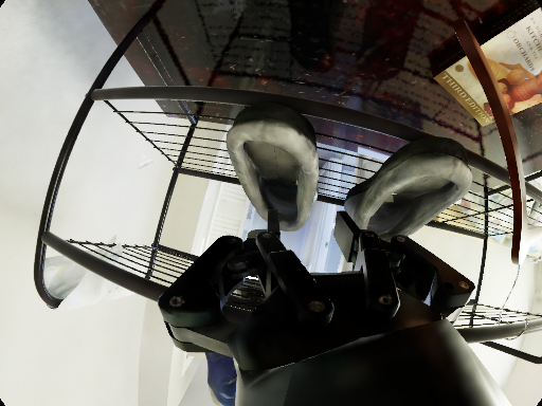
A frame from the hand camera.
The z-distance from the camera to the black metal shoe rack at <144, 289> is 14.9 cm.
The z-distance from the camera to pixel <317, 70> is 29.3 cm.
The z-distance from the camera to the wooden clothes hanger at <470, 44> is 9.2 cm.
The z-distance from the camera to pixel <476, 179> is 43.0 cm.
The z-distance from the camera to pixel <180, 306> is 7.1 cm.
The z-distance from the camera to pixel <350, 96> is 33.1 cm.
